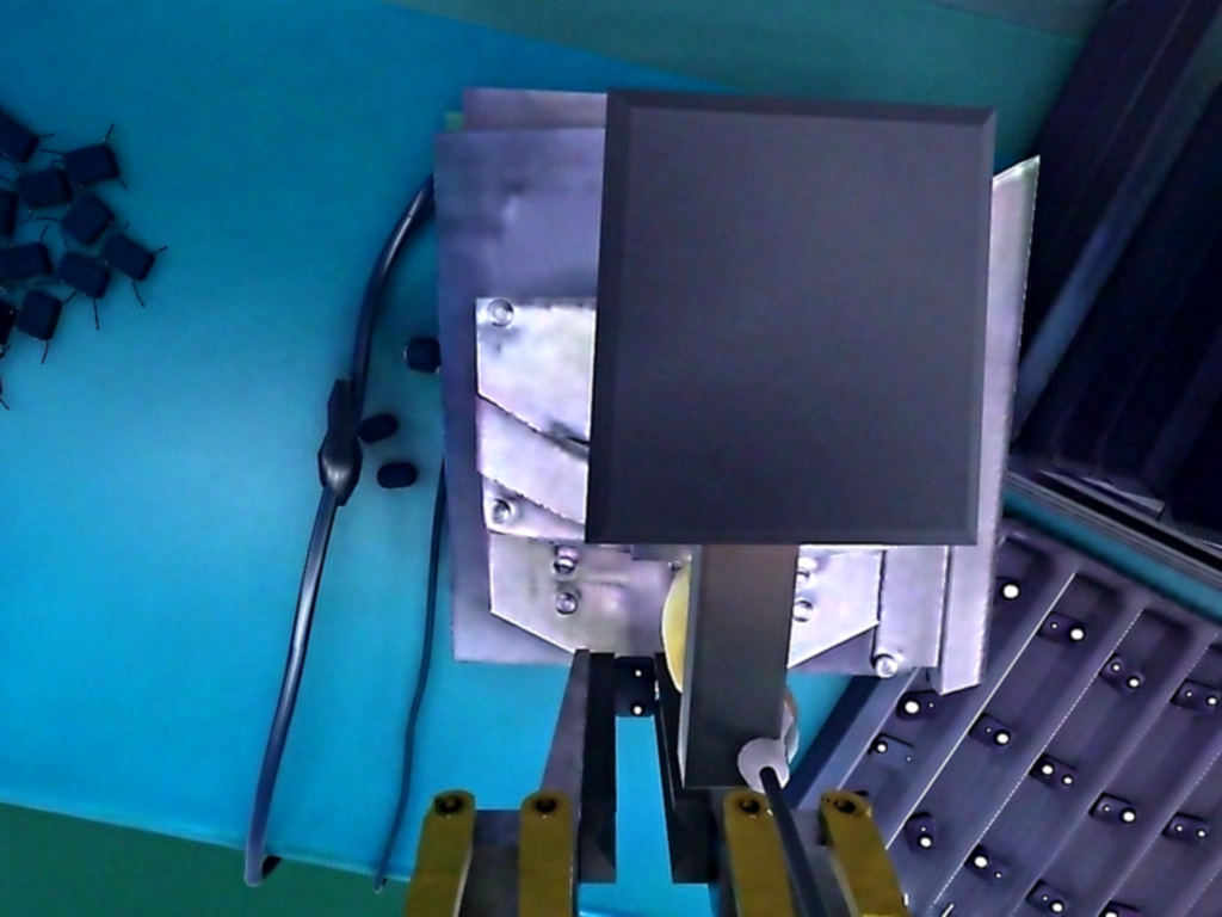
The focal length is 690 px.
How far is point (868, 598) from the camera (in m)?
0.222
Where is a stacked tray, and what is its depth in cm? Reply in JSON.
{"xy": [1149, 300], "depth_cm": 20.2}
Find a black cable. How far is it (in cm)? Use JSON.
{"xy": [337, 455], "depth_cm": 26.3}
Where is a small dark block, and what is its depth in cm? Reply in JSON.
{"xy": [895, 750], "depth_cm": 31.0}
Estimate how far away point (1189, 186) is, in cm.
20.6
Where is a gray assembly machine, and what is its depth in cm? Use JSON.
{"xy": [631, 418], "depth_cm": 5.8}
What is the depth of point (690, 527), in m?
0.060
